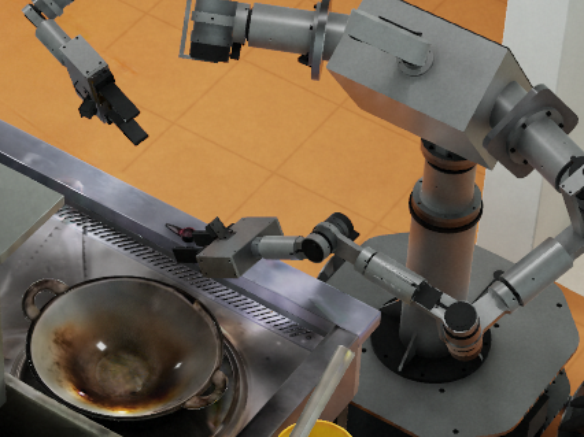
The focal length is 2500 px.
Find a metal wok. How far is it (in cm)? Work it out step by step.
Position in the image: (129, 340)
Edge pixels: (26, 352), (224, 343)
Span in pixels = √((224 - 26)² + (352 - 343)²) = 198 px
Real span ≈ 34.4 cm
Distance = focal length × real span / span in pixels = 2500 × 34.4 / 198 = 434.3 cm
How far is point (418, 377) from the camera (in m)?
5.048
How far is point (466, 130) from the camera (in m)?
4.353
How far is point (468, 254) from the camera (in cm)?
490.9
